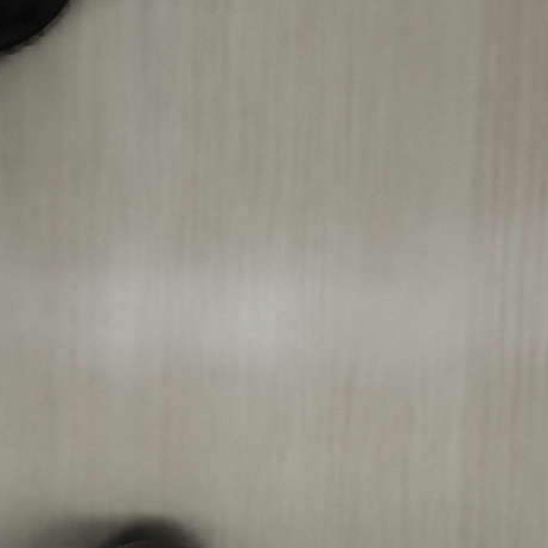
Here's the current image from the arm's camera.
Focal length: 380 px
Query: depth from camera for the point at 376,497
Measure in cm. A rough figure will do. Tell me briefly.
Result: Around 16 centimetres.
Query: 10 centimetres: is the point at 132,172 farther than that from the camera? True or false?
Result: True.
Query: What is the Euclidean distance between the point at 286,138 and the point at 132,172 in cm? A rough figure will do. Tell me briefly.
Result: roughly 6 centimetres
